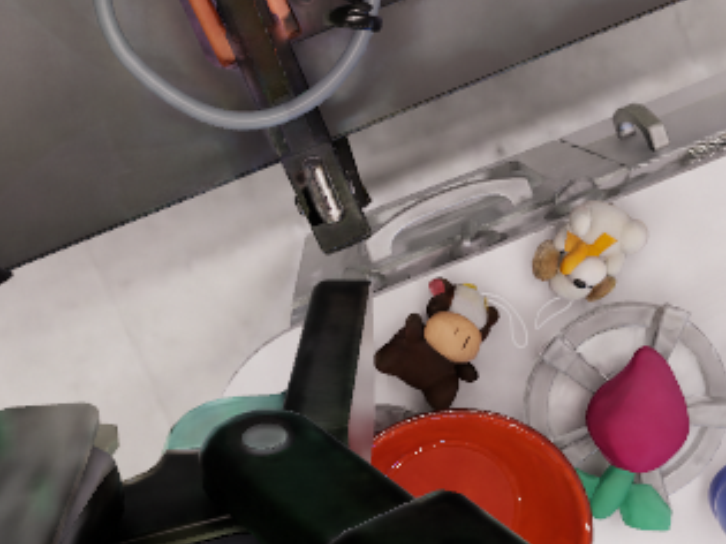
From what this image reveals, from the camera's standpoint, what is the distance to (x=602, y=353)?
29.75 inches

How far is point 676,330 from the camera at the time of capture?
0.736m

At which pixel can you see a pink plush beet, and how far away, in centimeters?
(637, 395), 70.7 centimeters

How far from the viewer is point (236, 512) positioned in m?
0.113

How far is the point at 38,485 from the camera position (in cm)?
10.6

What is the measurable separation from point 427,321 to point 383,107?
31.5cm

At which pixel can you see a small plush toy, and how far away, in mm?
[591, 268], 719 mm

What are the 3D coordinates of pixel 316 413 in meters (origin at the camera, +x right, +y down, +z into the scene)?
(-0.005, 0.014, 0.127)

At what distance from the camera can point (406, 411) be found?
742 millimetres

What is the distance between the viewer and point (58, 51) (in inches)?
16.47

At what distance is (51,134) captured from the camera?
16.67 inches

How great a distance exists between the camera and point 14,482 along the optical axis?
10.6cm

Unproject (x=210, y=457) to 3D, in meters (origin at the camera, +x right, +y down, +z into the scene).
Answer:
(-0.014, 0.017, 0.117)

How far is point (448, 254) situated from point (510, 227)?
0.046 meters

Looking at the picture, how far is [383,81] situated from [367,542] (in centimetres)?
33.8
